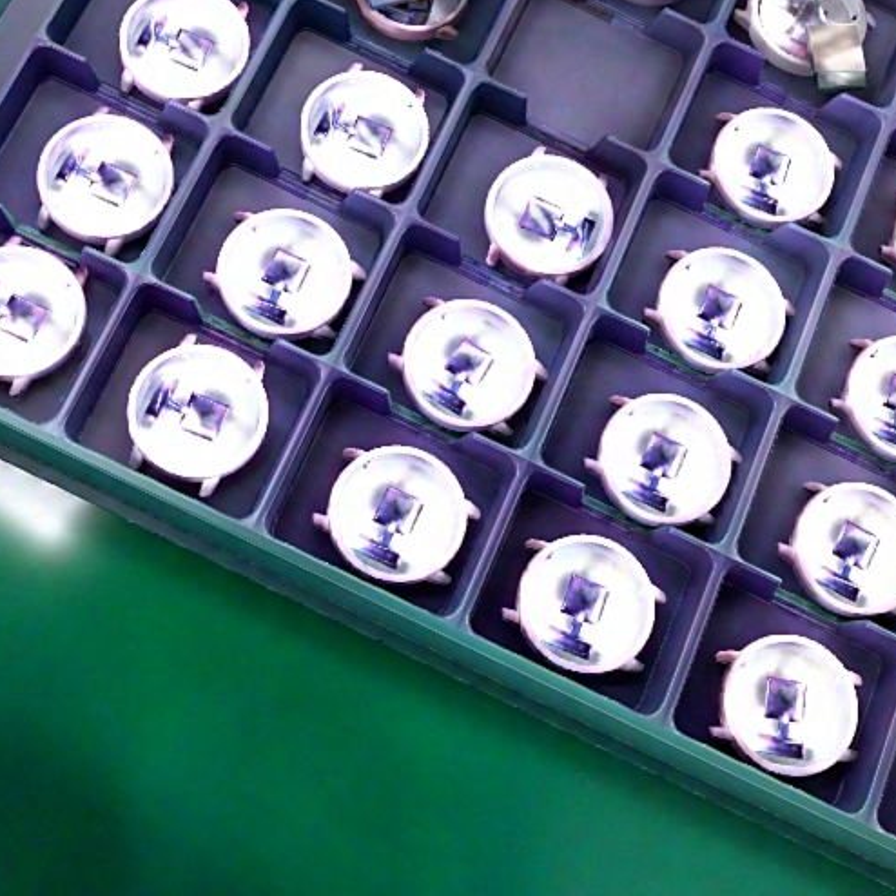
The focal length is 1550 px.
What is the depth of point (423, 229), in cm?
52.2
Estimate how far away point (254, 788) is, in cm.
48.1
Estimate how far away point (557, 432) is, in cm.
52.4
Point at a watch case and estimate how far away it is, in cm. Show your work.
Location: (106, 162)
Endpoints: (78, 239), (131, 119)
Size in the image = √((131 - 78)² + (239 - 119)²) = 131 px
True size ≈ 4.6 cm
Depth = focal length × true size / size in the image = 1550 × 4.6 / 131 = 54.4 cm
